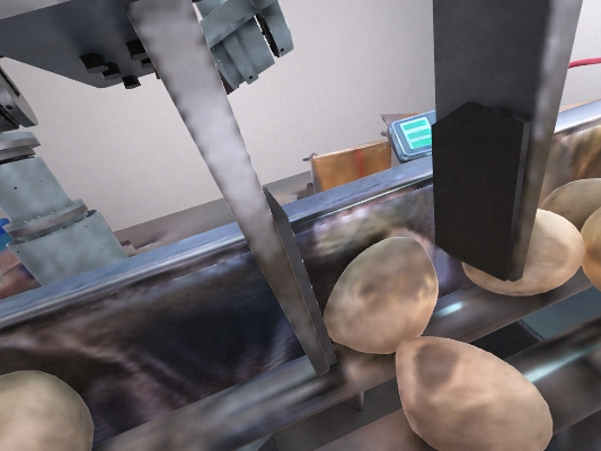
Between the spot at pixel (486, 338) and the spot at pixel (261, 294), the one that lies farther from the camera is the spot at pixel (486, 338).
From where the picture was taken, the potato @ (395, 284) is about 3 inches away.
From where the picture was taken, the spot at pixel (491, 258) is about 3 inches away.
